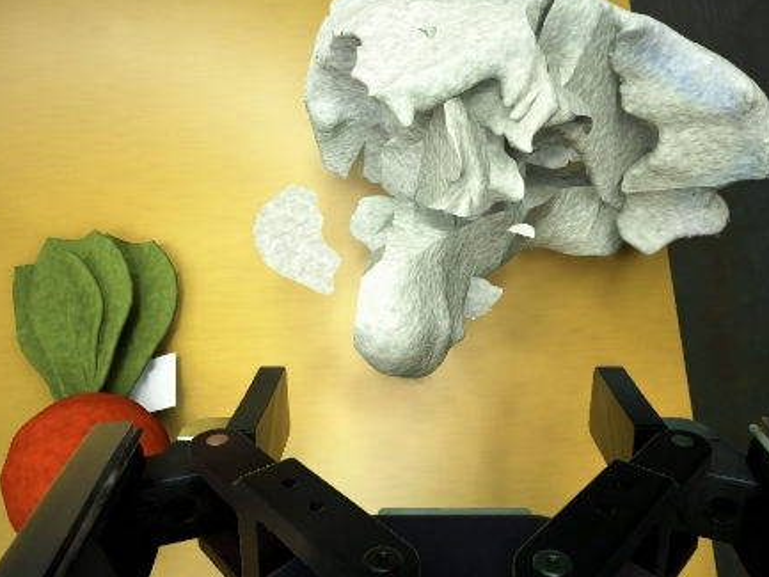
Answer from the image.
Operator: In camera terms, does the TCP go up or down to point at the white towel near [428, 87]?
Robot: I'd say up.
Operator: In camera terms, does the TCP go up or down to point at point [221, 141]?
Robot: I'd say up.
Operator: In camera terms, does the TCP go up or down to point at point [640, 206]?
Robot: I'd say up.
